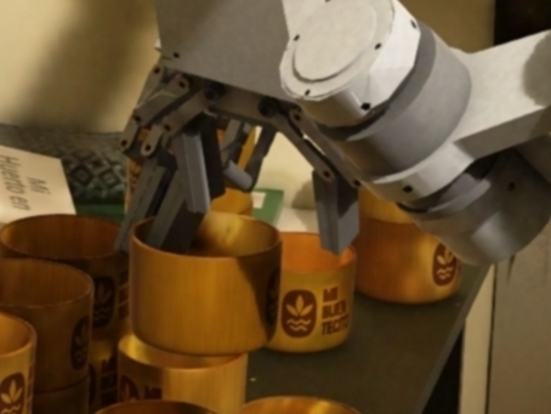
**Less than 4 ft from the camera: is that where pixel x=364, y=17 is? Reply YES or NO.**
NO

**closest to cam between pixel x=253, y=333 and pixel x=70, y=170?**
Pixel x=253, y=333

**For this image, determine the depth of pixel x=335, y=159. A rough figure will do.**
8 ft

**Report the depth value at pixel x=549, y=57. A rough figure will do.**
6 ft

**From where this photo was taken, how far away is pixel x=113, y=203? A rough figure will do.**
10 ft

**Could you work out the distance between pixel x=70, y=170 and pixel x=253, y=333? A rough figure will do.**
2 ft

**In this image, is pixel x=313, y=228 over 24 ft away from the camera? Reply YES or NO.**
NO

